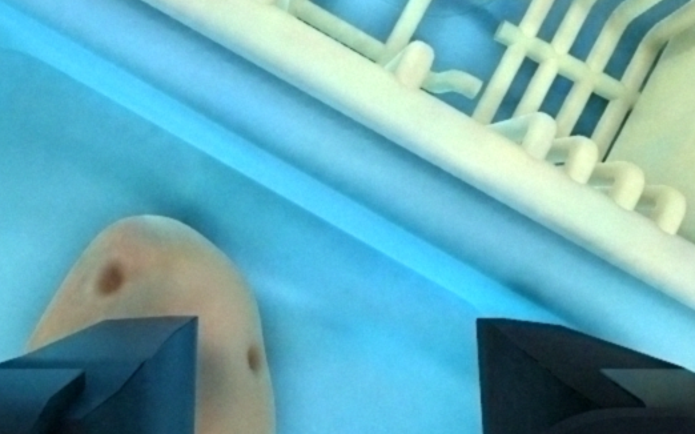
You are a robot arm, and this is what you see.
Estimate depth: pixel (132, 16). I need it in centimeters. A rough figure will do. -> 10
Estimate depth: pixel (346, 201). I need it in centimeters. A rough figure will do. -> 12
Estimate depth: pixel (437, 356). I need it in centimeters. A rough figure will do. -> 17
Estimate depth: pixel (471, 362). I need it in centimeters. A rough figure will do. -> 17
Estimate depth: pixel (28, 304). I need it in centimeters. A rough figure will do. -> 15
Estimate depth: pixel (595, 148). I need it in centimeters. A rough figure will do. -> 11
